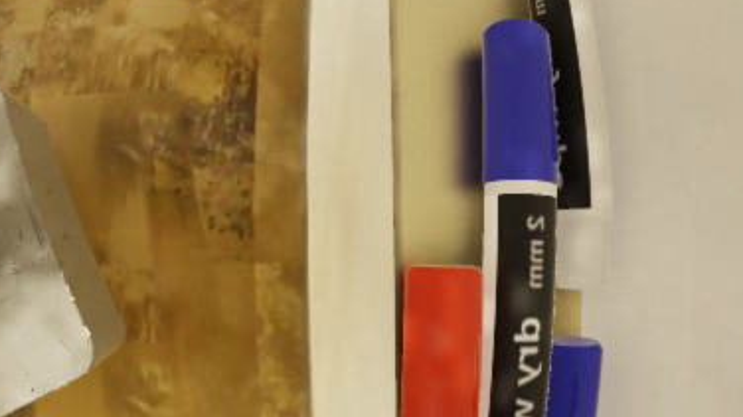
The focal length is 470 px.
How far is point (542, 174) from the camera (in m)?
0.099
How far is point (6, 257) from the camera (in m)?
0.540
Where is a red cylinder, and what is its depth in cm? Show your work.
Position in the image: (453, 400)
Edges: (403, 360), (482, 362)
Size in the image = sqrt((482 - 403)**2 + (362 - 360)**2) = 79 px
Real size ~ 1.7 cm
Depth = focal length * real size / size in the image = 470 * 1.7 / 79 = 10.1 cm
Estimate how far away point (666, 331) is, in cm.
9.4
